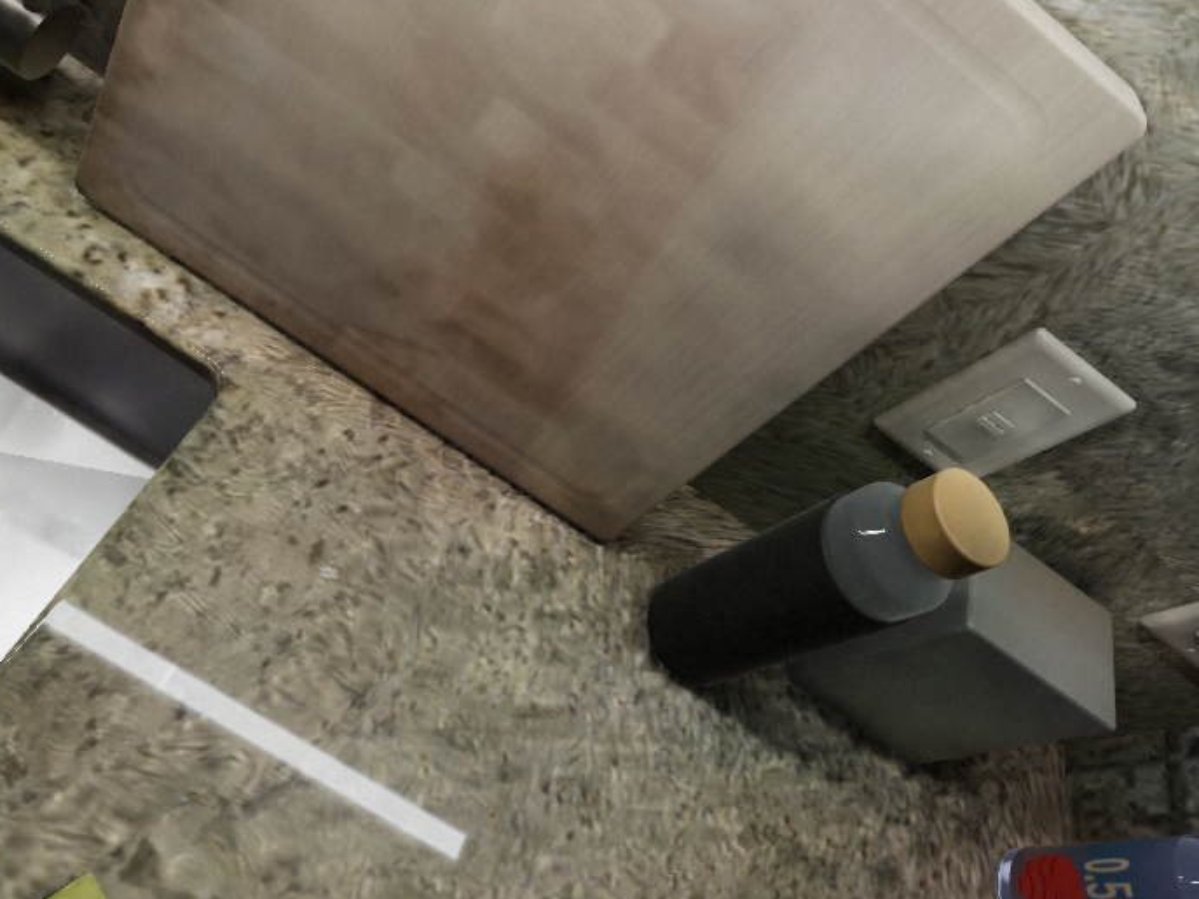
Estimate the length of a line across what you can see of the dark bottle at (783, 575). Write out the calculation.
Actual size ≈ 6.8 cm
Opposite edges: (762, 531), (820, 651)
Size in the image = √((820 − 762)² + (651 − 531)²) = 133 px
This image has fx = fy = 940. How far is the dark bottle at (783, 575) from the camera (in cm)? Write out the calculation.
Distance = focal length × actual size / size in the image = 940 × 6.8 / 133 = 48.1 cm
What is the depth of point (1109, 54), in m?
0.368
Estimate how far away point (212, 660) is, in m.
0.454
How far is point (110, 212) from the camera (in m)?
0.528
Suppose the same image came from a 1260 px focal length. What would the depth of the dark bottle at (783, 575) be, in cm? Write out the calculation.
Distance = focal length × actual size / size in the image = 1260 × 6.8 / 133 = 64.4 cm
